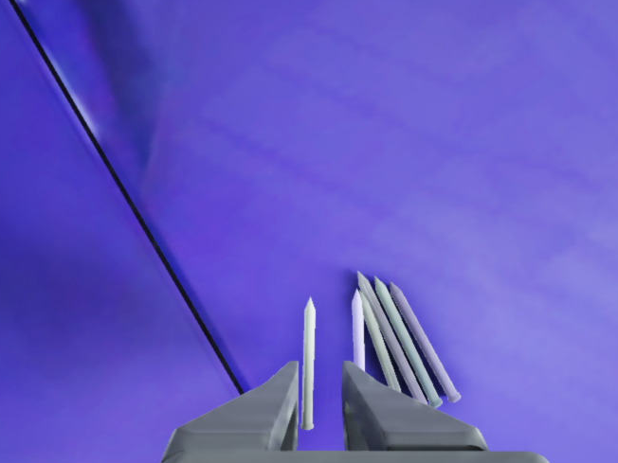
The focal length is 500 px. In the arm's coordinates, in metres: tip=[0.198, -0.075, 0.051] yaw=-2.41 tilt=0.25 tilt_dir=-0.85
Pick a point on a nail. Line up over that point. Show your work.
Nail: pixel (308, 404)
Spot straight below the gripper: (319, 360)
Error right in the picture ≈ -0.004 m
Error up in the picture ≈ -0.015 m
Picture right, in the arm's axes = (cos(yaw), sin(yaw)) = (cos(-2.41), sin(-2.41)) = (-0.744, -0.668)
Picture up, in the arm's axes = (-sin(yaw), cos(yaw)) = (0.668, -0.744)
Move = error right · picture right + error up · picture up = -0.004 · (-0.744, -0.668) + (-0.015) · (0.668, -0.744) = (-0.007, 0.014) m
Goal = tip + move = (0.198, -0.075) + (-0.007, 0.014) = (0.191, -0.061) m
Length of the move = √((-0.007)² + 0.014²) = 0.016 m
Lined up already (within 0.02 m)? 0.016 < 0.02, so yes
